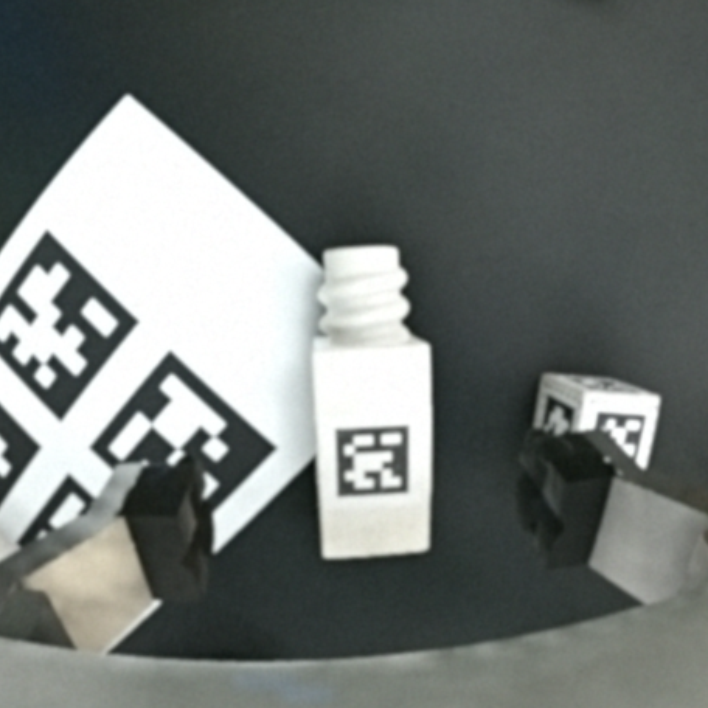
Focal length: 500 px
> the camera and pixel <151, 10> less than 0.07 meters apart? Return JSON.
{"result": false}
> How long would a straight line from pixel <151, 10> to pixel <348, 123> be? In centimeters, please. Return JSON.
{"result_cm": 8.2}
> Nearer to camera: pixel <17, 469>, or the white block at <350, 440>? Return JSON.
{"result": "white block at <350, 440>"}
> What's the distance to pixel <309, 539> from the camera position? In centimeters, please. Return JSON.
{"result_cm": 16.5}
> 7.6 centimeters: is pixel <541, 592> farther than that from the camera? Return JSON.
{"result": true}
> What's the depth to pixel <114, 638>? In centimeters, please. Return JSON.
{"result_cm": 6.1}
